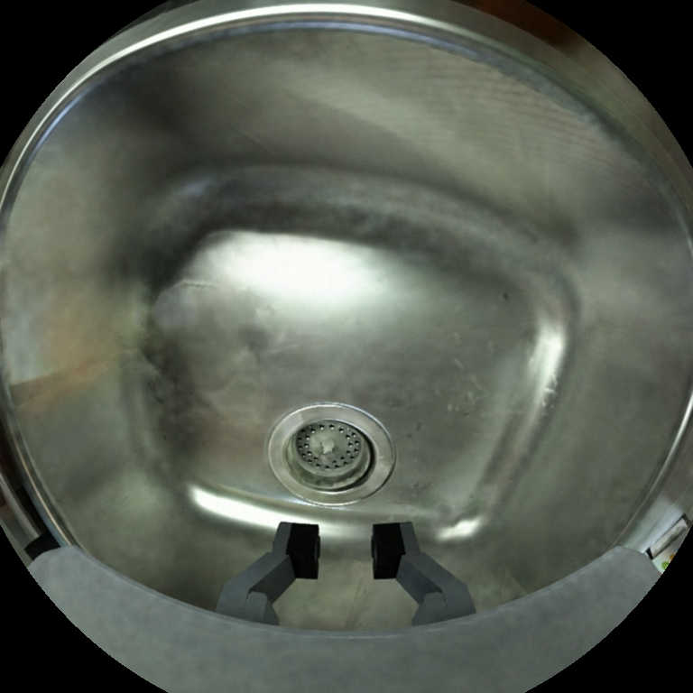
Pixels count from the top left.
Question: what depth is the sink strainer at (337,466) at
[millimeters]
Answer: 260 millimeters

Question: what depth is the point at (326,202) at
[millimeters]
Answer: 173 millimeters

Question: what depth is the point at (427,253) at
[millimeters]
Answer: 191 millimeters

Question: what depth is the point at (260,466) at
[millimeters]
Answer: 231 millimeters

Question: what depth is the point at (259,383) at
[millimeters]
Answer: 213 millimeters

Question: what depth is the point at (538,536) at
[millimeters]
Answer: 160 millimeters

